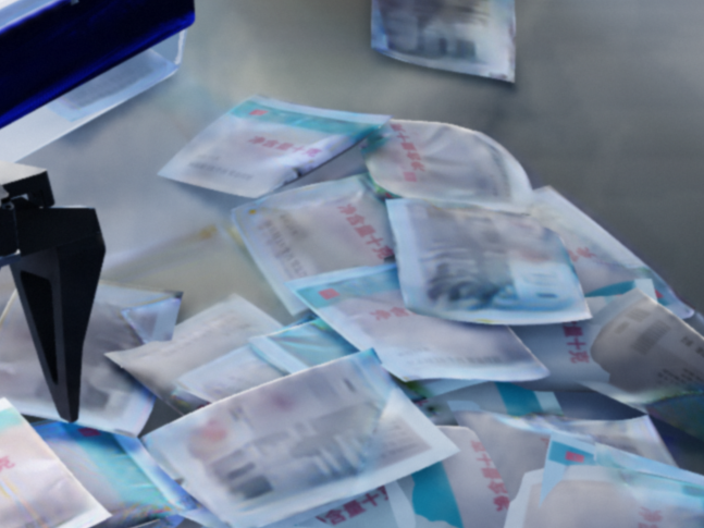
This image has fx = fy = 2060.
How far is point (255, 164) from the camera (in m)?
1.02
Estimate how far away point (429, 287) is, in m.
0.94
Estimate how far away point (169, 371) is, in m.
0.89
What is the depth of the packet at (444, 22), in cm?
117.3
